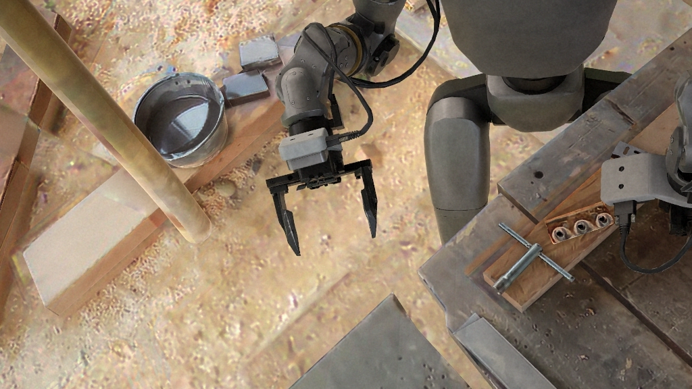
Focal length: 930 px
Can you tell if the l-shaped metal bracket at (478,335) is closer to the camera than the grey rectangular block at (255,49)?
Yes.
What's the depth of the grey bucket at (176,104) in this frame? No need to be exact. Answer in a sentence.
The distance between the lens and the grey bucket at (176,104) is 2.2 m.
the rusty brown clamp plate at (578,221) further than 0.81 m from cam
Yes.
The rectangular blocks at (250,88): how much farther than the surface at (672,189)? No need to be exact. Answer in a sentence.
Subtracting the depth of the surface at (672,189) from that of the rectangular blocks at (250,88) gives 1.2 m.
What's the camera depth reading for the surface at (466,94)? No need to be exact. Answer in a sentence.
The distance from the camera to the surface at (466,94) comes out to 1.3 m.
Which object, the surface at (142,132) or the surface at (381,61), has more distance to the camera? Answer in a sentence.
Out of the surface at (142,132) and the surface at (381,61), the one further from the camera is the surface at (142,132).
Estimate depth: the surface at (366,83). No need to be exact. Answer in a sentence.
The distance from the camera to the surface at (366,83) comes out to 1.2 m.
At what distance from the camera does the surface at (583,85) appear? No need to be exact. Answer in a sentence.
Relative to the camera, the surface at (583,85) sits at a depth of 1.3 m.
